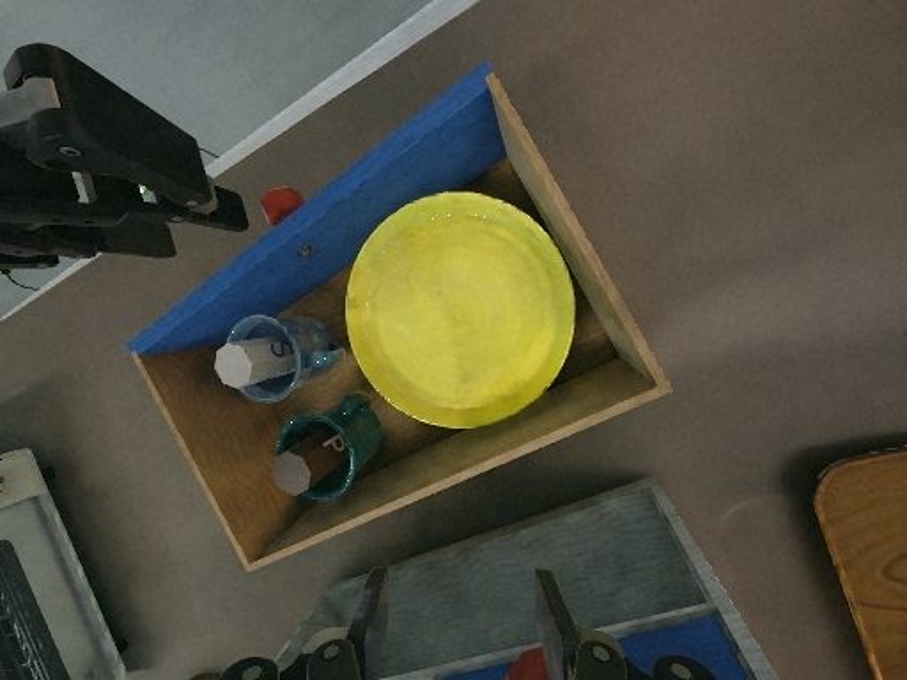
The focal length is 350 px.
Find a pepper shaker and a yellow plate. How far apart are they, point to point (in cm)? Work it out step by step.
Pepper shaker: pixel (291, 473), depth: about 27.6 cm
Yellow plate: pixel (441, 280), depth: about 29.3 cm
Difference in the image plane: about 19.3 cm
Depth difference = 29.3 - 27.6 = 1.7 cm
Straight-line distance = sqrt(difference in the image plane^2 + depth difference^2) = sqrt(19.3^2 + 1.7^2) = 19.4 cm
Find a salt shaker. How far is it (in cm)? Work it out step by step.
Pixel: (241, 369)
Opposite edges: (249, 340), (260, 382)
Span in the image = sqrt((260 - 249)^2 + (382 - 340)^2) = 43 px
Real span: about 3.6 cm
Depth = focal length * real span / span in the image = 350 * 3.6 / 43 = 29.3 cm
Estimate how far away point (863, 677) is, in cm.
28.7
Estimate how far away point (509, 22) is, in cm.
29.3
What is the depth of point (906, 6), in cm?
22.8
